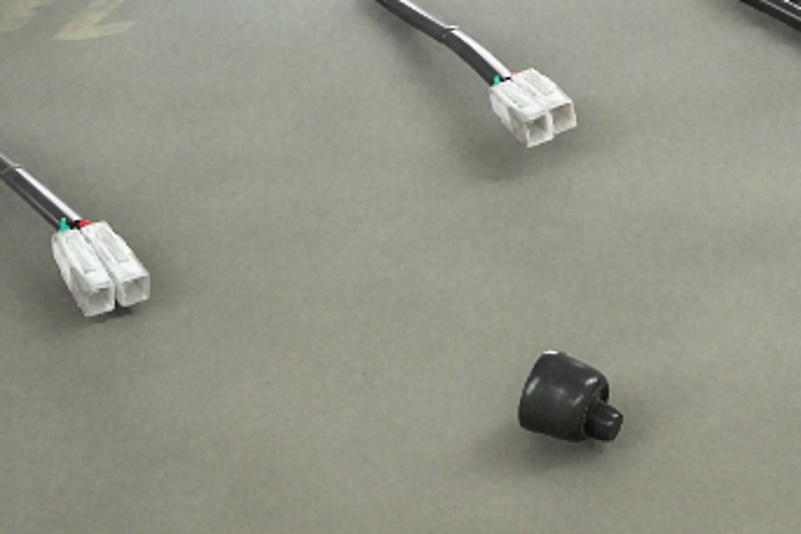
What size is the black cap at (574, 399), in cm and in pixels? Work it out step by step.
Real span ~ 2.3 cm
Edges: (524, 384), (622, 414)
Span in pixels = sqrt((622 - 524)**2 + (414 - 384)**2) = 102 px
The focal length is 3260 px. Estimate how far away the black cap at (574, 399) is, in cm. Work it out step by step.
Depth = focal length * real span / span in pixels = 3260 * 2.3 / 102 = 73.5 cm
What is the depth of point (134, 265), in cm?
77.5
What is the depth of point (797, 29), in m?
0.90
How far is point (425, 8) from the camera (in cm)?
90.4
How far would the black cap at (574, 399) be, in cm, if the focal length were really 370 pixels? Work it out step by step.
Depth = focal length * real span / span in pixels = 370 * 2.3 / 102 = 8.3 cm
